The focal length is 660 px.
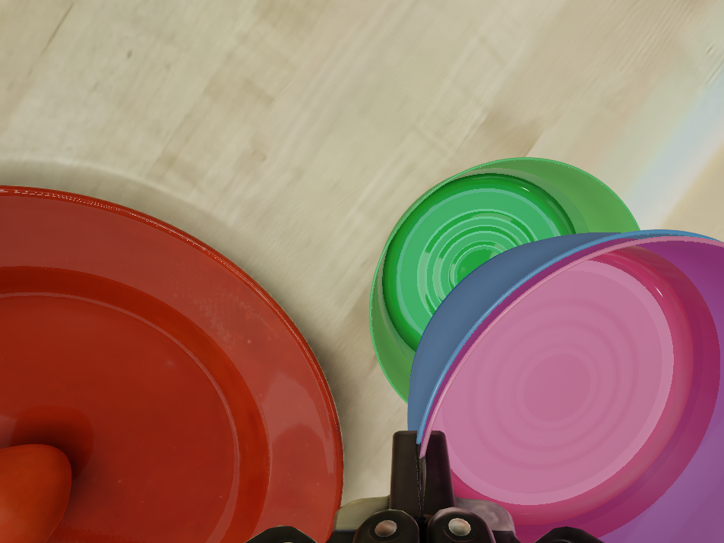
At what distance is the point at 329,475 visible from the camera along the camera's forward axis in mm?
303

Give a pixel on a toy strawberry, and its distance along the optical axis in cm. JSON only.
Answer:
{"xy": [32, 481], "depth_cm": 27.3}

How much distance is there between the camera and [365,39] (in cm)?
27.7

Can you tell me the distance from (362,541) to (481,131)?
212mm

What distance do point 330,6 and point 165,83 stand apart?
2.89 inches

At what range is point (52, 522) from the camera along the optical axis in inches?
10.94

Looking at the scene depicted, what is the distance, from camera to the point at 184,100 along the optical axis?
275 millimetres

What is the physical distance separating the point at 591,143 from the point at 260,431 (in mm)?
201

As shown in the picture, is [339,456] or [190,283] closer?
[190,283]

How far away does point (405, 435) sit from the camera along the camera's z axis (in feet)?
0.537

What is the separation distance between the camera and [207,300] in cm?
27.8

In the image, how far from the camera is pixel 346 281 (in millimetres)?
305

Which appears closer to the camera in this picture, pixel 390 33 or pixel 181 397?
pixel 390 33

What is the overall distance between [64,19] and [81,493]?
204 millimetres

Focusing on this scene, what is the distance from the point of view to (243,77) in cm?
27.5

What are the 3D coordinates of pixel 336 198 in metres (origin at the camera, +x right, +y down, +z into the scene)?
(-0.011, -0.032, 0.294)

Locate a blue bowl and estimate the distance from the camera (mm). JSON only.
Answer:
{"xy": [473, 291], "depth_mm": 177}

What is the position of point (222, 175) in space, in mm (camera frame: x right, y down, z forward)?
(-59, -41, 285)
